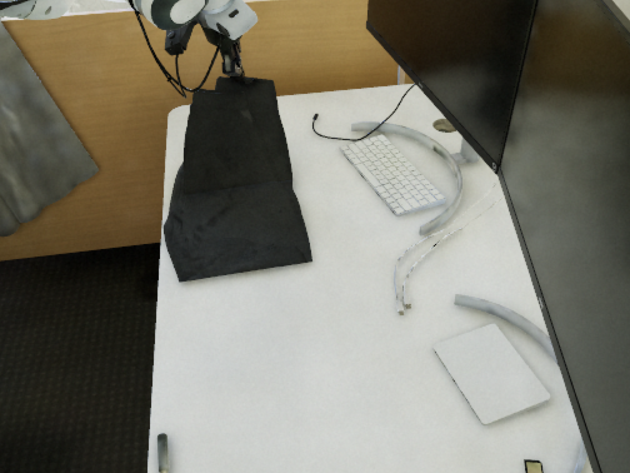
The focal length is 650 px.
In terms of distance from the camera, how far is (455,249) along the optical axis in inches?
47.47

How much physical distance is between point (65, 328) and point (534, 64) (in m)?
1.75

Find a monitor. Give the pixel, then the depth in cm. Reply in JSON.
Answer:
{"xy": [606, 193], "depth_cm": 63.9}

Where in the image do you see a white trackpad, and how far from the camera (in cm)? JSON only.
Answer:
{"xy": [483, 377], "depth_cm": 97.2}

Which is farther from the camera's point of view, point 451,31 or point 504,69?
point 451,31

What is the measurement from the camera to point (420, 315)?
3.553 ft

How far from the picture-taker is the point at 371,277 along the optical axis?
1.16 metres

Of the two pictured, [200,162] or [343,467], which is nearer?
[343,467]

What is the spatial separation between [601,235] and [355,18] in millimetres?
1165

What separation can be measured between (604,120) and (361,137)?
0.89 meters

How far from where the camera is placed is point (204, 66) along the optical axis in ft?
5.53

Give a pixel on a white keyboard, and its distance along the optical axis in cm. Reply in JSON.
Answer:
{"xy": [404, 199], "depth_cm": 131.3}

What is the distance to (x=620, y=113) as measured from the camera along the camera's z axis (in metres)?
0.61

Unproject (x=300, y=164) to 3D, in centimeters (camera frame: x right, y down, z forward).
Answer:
(-3.1, -15.9, 143.9)

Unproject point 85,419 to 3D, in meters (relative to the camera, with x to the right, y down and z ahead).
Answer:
(-0.652, 0.522, 1.855)

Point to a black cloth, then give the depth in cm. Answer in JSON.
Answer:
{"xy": [251, 192], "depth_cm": 134.4}

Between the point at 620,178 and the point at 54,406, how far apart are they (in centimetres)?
174.8

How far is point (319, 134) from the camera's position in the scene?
151.9cm

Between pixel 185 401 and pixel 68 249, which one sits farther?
pixel 68 249

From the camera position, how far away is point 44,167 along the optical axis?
1783mm

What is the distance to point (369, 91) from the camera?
1.68 metres
